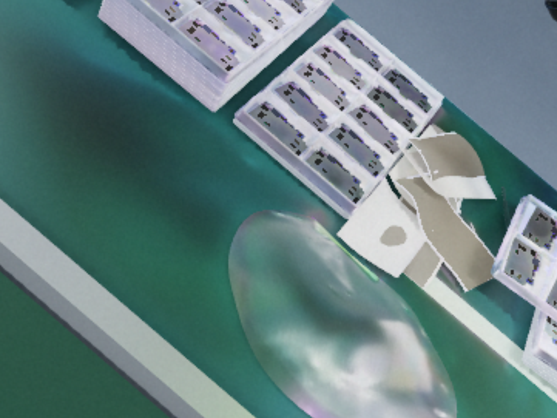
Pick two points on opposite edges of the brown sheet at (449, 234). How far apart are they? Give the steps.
Actual span ≈ 19.7 cm
Edges: (406, 177), (485, 282)
Apparent span = √((485 − 406)² + (282 − 177)²) = 131 px
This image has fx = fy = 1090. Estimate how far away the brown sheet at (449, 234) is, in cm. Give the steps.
Distance from the camera = focal length × actual span / apparent span = 1090 × 19.7 / 131 = 163.9 cm
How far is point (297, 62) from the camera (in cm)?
171.9
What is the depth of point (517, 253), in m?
1.660
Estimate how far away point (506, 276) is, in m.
1.603
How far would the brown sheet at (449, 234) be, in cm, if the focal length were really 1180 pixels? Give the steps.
Distance from the camera = focal length × actual span / apparent span = 1180 × 19.7 / 131 = 177.5 cm
